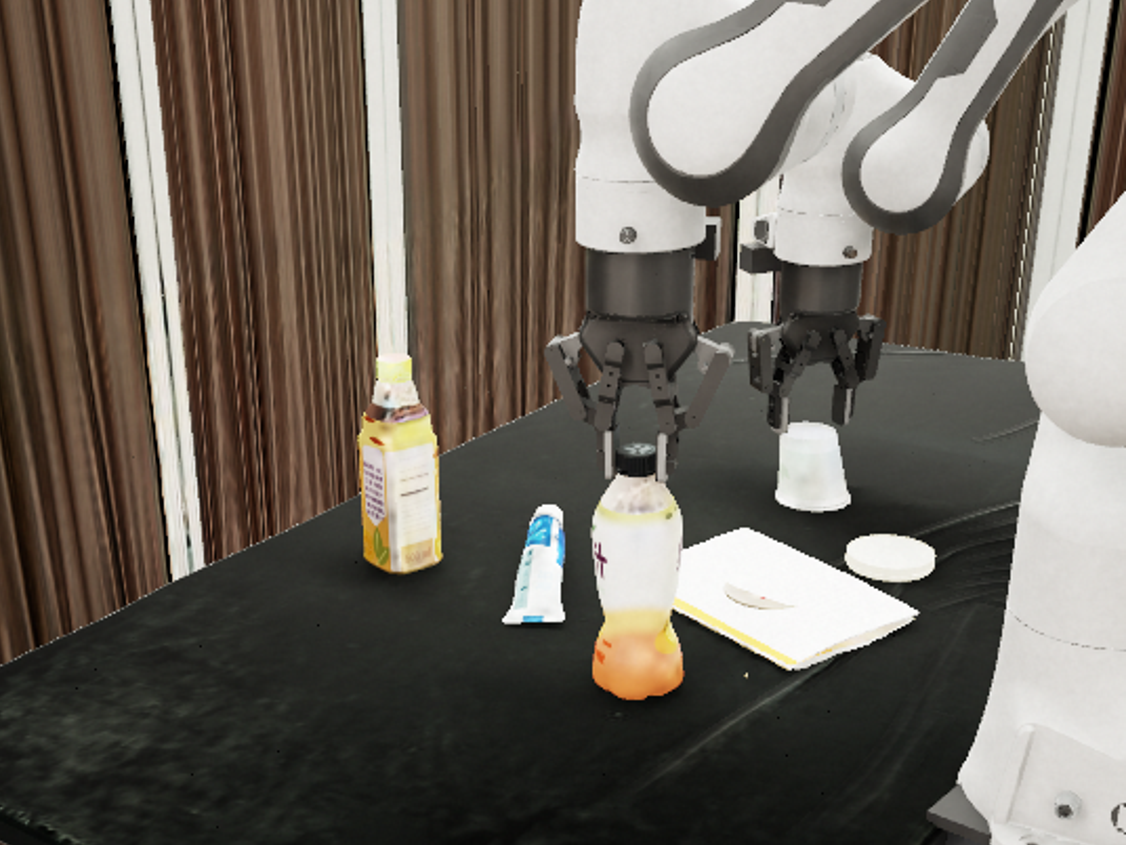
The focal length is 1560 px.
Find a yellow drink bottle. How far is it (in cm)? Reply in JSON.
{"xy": [387, 539], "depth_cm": 140.5}
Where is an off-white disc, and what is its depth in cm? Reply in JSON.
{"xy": [883, 562], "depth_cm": 139.4}
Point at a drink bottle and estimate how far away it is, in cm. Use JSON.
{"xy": [631, 642], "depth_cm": 118.0}
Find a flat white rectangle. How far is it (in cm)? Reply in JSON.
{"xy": [820, 612], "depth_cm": 129.9}
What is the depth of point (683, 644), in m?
1.284
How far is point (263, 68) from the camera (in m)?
1.863
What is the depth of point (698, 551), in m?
1.412
